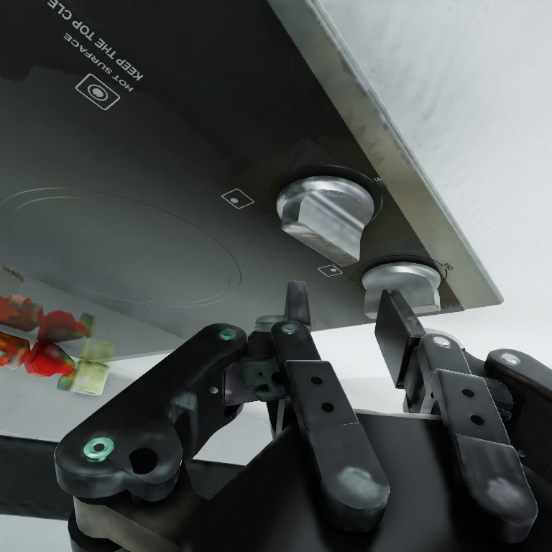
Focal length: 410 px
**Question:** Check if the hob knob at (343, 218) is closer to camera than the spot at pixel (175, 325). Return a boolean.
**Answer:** True

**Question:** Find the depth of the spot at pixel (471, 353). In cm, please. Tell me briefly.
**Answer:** Along the camera's viewing axis, the spot at pixel (471, 353) is 35.2cm out.

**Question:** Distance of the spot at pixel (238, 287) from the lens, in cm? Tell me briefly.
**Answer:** In this image, the depth of the spot at pixel (238, 287) is roughly 27.0cm.

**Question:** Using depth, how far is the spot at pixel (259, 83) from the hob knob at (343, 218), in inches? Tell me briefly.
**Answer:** The estimated distance from the hob knob at (343, 218) to the spot at pixel (259, 83) is 2.6in.

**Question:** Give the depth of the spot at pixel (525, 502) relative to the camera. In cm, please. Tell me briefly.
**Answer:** The camera sees the spot at pixel (525, 502) at a depth of 7.0cm.

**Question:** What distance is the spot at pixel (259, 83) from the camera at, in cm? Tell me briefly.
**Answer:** In this image, the depth of the spot at pixel (259, 83) is roughly 12.9cm.

